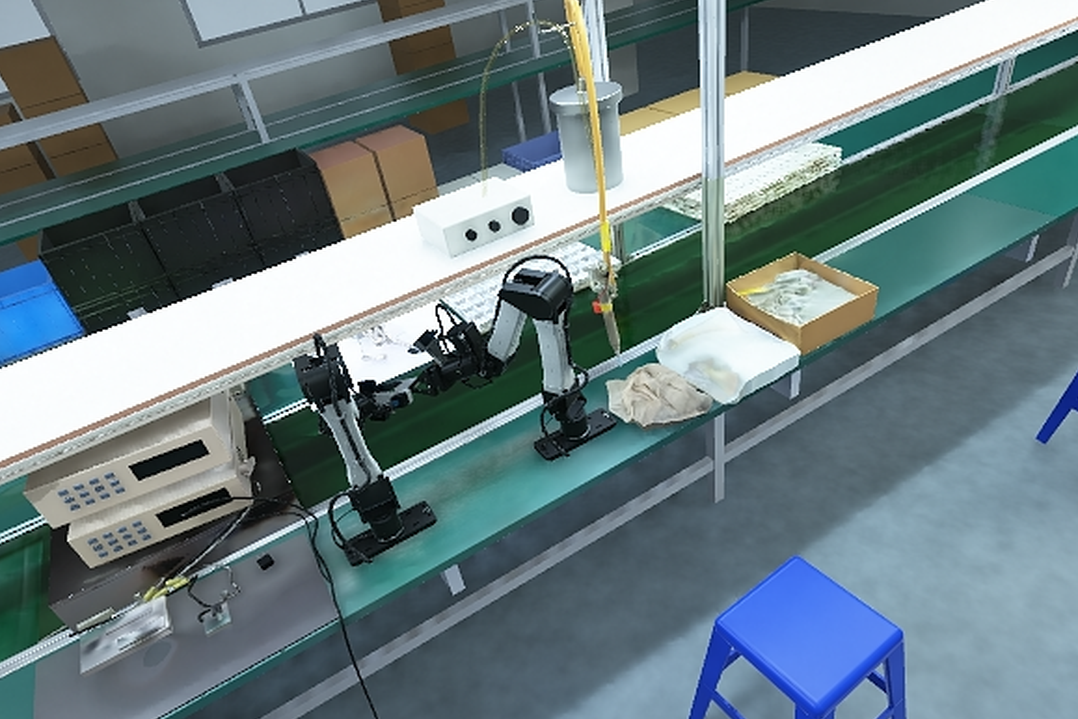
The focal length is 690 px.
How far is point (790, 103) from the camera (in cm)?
203.3
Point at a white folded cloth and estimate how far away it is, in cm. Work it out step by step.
Position in the image: (706, 358)
Edge pixels: (671, 327), (770, 381)
Size in the image = √((770 - 671)² + (381 - 327)²) = 113 px
True size ≈ 30.2 cm
Distance from the camera = focal length × true size / size in the image = 690 × 30.2 / 113 = 184.4 cm
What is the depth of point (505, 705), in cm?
193.7
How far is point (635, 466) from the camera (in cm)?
259.7
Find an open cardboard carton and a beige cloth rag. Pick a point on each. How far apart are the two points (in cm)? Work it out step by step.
Open cardboard carton: pixel (849, 315), depth ≈ 175.5 cm
Beige cloth rag: pixel (641, 392), depth ≈ 165.1 cm
Gap in the image plane ≈ 58.1 cm
Depth gap = 175.5 - 165.1 = 10.4 cm
Total distance = √(gap in the image plane² + depth gap²) = √(58.1² + 10.4²) = 59.0 cm
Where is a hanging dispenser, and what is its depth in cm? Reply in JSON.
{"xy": [594, 274], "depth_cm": 161.1}
